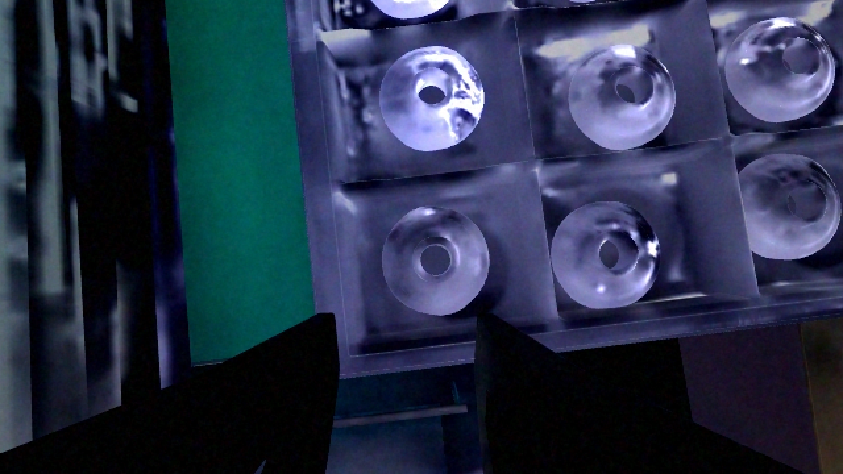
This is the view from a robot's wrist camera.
### From the jaws, how far left or right is the spot at (307, 38)? (in inches) Answer in a sentence.
It's 1.5 inches left.

### How far above or below the gripper's pointing line does the spot at (307, 38) sit in the in-hand camera? (in inches) Tell me briefly.
Approximately 2.1 inches up.

### Across and up/down, how far is the spot at (229, 112) from where the TCP is pointing? (in inches) Answer in a sentence.
Correction is 3.2 inches left and 1.0 inches up.

